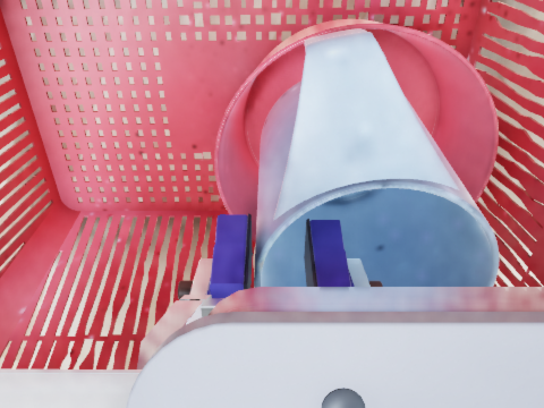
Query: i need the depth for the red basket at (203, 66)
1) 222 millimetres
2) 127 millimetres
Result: 1) 222 millimetres
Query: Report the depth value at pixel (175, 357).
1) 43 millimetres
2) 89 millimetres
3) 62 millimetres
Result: 3) 62 millimetres
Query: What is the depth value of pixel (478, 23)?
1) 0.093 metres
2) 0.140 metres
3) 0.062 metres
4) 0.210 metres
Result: 4) 0.210 metres
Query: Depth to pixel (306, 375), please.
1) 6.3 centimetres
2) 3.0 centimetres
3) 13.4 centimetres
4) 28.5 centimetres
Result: 1) 6.3 centimetres
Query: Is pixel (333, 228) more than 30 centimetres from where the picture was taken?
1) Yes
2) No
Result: 2) No
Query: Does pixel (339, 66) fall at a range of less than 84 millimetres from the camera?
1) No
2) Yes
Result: 1) No
